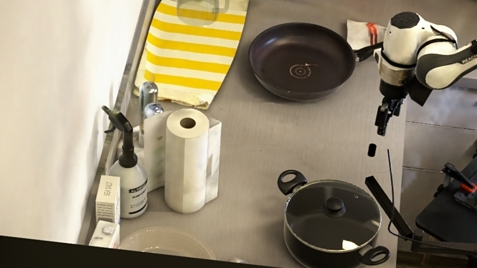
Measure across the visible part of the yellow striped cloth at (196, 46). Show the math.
Real size ≈ 26.6 cm
Edges: (148, 33), (233, 57)
Apparent size = √((233 − 148)² + (57 − 33)²) = 88 px
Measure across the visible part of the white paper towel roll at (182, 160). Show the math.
Real size ≈ 19.7 cm
Edges: (144, 160), (219, 160)
Apparent size = 219 − 144 = 75 px
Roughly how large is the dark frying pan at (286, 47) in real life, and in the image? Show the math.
Real size ≈ 30.7 cm
Edges: (249, 48), (351, 74)
Apparent size = √((351 − 249)² + (74 − 48)²) = 105 px
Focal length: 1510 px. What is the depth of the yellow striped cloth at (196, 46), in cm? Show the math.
Distance from the camera = focal length × real size / apparent size = 1510 × 26.6 / 88 = 456.4 cm
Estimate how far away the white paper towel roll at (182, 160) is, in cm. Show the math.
Distance from the camera = focal length × real size / apparent size = 1510 × 19.7 / 75 = 396.6 cm
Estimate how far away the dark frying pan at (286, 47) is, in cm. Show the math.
Distance from the camera = focal length × real size / apparent size = 1510 × 30.7 / 105 = 441.5 cm
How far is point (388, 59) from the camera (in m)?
3.70
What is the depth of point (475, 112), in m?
4.55
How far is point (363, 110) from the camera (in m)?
4.31
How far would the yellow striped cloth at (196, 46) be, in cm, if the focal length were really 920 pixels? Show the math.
Distance from the camera = focal length × real size / apparent size = 920 × 26.6 / 88 = 278.1 cm
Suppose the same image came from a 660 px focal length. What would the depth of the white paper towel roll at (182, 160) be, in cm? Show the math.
Distance from the camera = focal length × real size / apparent size = 660 × 19.7 / 75 = 173.4 cm
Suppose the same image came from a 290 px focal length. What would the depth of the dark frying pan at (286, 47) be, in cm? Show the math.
Distance from the camera = focal length × real size / apparent size = 290 × 30.7 / 105 = 84.8 cm
